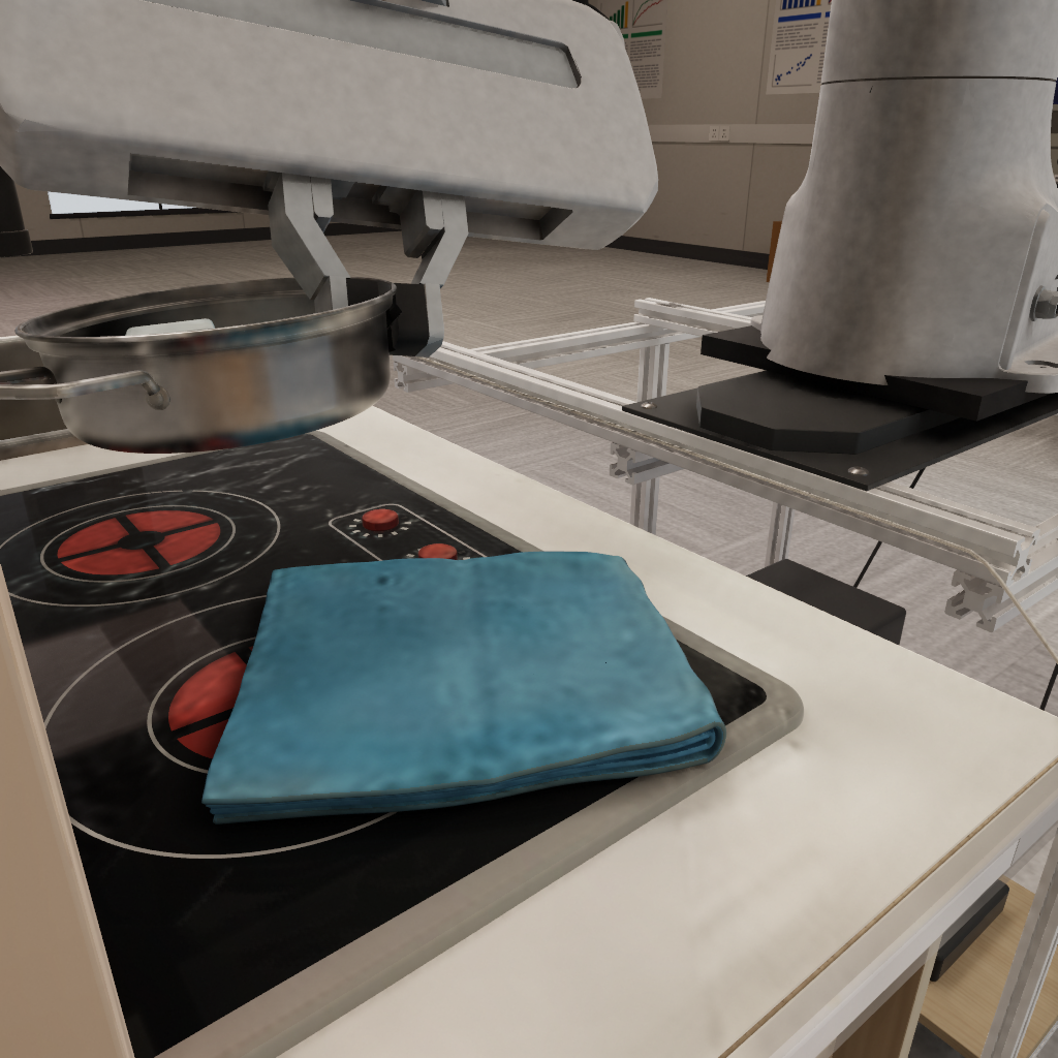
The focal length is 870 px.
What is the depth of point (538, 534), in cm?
31.3
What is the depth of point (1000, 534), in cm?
33.2
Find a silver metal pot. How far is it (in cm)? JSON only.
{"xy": [226, 375], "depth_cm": 20.6}
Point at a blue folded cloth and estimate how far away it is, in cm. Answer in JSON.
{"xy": [331, 723], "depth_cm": 19.1}
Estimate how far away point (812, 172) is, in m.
0.46
